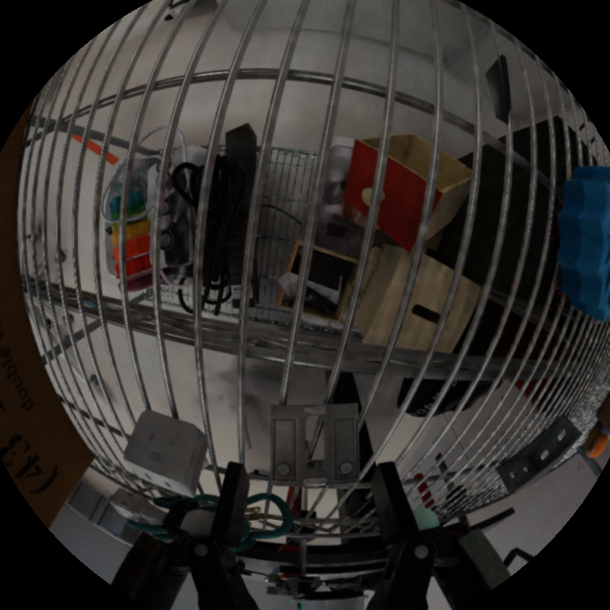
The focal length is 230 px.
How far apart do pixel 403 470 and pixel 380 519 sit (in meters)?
1.651

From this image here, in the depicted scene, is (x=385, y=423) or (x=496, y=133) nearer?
(x=496, y=133)

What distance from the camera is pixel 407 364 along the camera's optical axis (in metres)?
0.110

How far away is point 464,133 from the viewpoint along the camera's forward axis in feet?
1.903

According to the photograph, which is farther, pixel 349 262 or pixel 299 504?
pixel 299 504

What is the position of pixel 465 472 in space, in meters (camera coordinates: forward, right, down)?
(0.142, 0.148, 0.156)

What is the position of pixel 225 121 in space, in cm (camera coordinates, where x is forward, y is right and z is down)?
(60.3, -27.4, -62.9)

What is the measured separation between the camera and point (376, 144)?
9.15 inches

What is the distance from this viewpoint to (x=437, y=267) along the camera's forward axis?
281mm

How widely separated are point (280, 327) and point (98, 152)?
1.163 m

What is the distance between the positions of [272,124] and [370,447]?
22.73 inches

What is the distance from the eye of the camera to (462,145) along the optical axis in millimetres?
601

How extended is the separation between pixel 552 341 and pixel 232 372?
1.067 metres

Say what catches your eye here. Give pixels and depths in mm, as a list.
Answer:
- grey metal bracket (341, 438): 91 mm
- white power adapter (178, 470): 82 mm

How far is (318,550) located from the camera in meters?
0.239

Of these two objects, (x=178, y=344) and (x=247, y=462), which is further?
(x=247, y=462)

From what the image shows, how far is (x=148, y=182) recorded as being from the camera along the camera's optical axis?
440 mm

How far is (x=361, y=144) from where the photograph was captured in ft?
0.692
